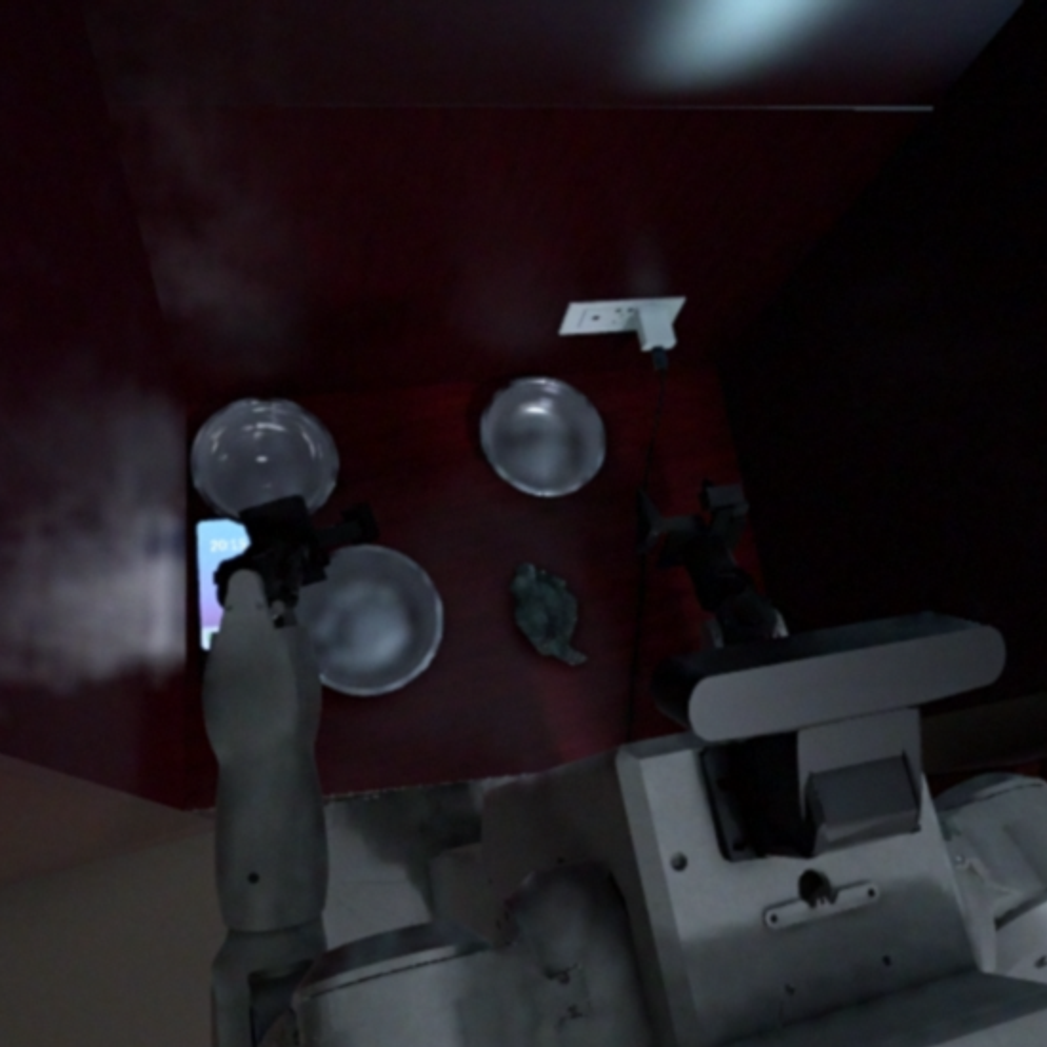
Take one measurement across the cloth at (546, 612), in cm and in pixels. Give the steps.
Actual size: about 11.6 cm
Endpoints: (538, 571), (555, 656)
Size in pixels = sqrt((555 - 538)^2 + (656 - 571)^2) = 87 px
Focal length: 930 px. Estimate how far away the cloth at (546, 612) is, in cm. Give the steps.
Depth = focal length * actual size / size in pixels = 930 * 11.6 / 87 = 124.0 cm
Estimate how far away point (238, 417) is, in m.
1.193
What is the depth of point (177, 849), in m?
1.742
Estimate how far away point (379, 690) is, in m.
1.116
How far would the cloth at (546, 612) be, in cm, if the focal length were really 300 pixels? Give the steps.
Depth = focal length * actual size / size in pixels = 300 * 11.6 / 87 = 40.0 cm
